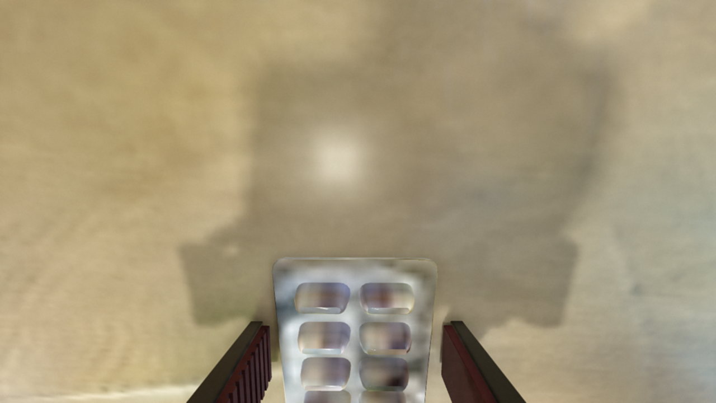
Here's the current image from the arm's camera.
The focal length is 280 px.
Pixel (256, 356) has a depth from the camera of 9.2 cm.
For pixel (417, 393) versus pixel (480, 364), the deeper object is pixel (417, 393).
The camera is separated from pixel (335, 378) by 10.3 cm.
